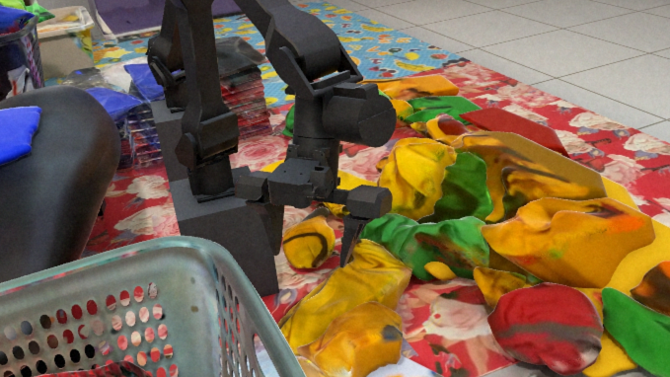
Say the depth of the grey plastic basket at x=199, y=361. [centimeters] Roughly is fine. Format: JSON
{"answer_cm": 74}
Measure the straight-line distance from the small yellow cloth at x=309, y=238 to the point at x=177, y=117. [centimeters] Roughly is fine. Format: JSON
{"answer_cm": 42}
The small yellow cloth at x=309, y=238 is how far from the camera? [centimeters] Roughly is fine. Format: JSON
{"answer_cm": 117}
From the viewpoint of this shot, is the point at x=154, y=249 under 100 centimeters away? Format: JSON
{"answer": true}
